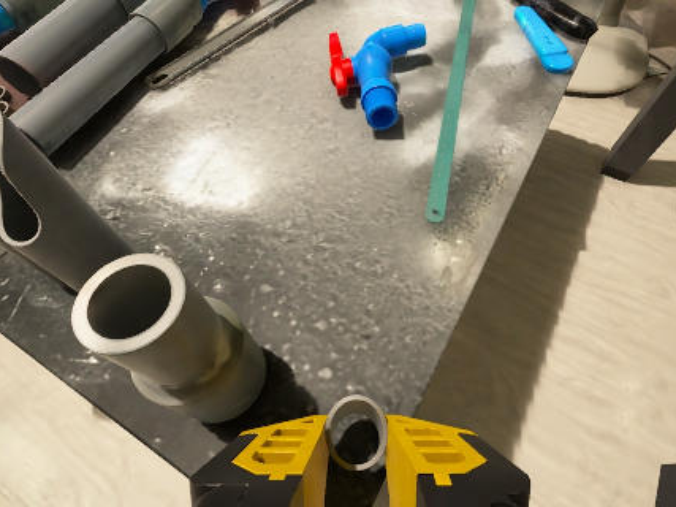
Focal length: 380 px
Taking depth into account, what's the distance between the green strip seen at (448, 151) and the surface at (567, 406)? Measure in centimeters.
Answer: Somewhere around 34.8cm.
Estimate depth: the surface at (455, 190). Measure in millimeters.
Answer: Approximately 231mm.
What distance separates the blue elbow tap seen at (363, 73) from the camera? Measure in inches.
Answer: Around 10.2in.
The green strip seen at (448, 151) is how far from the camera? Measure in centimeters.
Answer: It's 24.6cm away.
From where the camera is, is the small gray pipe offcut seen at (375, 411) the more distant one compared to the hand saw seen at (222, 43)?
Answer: nope
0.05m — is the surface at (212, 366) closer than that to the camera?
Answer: nope
